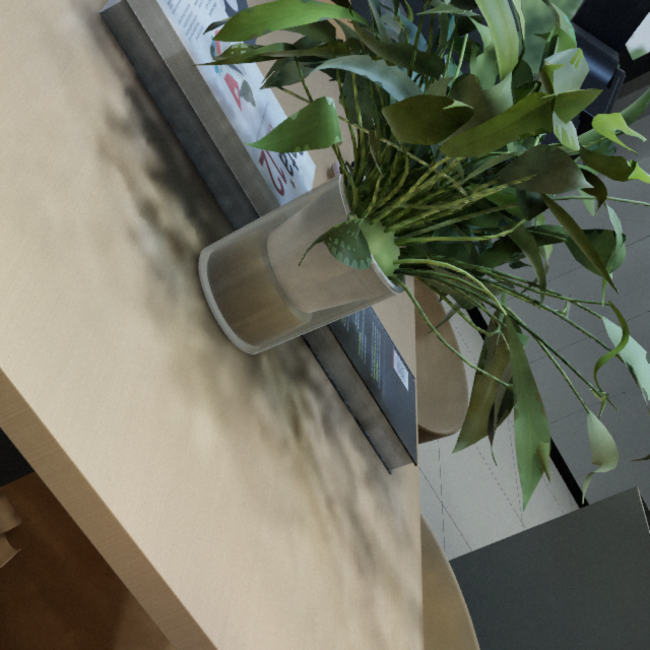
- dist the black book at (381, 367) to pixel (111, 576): 353 mm
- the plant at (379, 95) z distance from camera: 1045 mm
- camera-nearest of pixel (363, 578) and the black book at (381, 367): pixel (363, 578)
